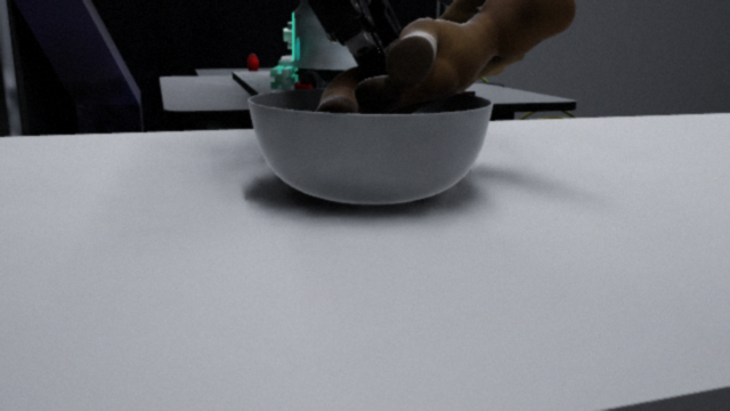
- is the surface at [79, 200] nearer to camera compared to the surface at [164, 161]
(Y/N)
- Y
- Is the grey bowl at [392, 146] less than 0.2 meters away from where the picture was taken? (Y/N)
- N
- what depth is the surface at [111, 159] at
(in meters)
- Around 0.566 meters.
